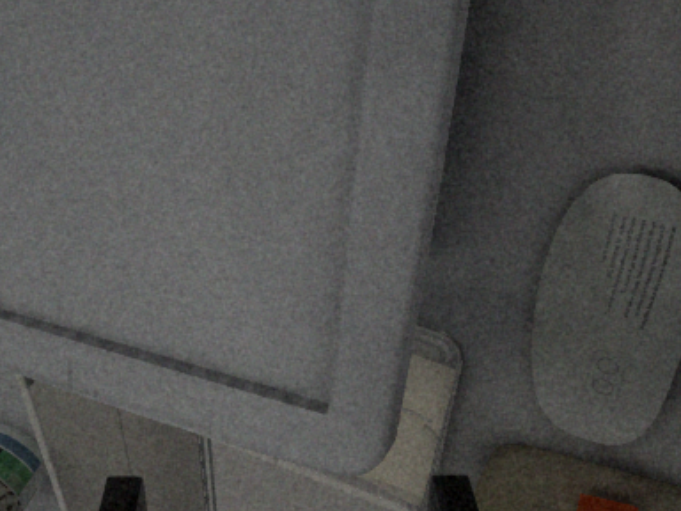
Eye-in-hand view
I need to know whether the surface at <359, 149> is less than 20 cm from the hand's fingertips.
[A] Yes [B] No
[A] Yes
Along the gripper's pointing direction, would the surface at <486, 254> lie beyond a 14 cm advance?
[A] Yes [B] No
[A] Yes
how far the surface at <64, 261> from gripper fingers
[A] 18.3 cm [B] 9.5 cm
[A] 18.3 cm
which way to nudge the arm for the surface at <486, 254>, left or right
[A] right [B] left
[A] right
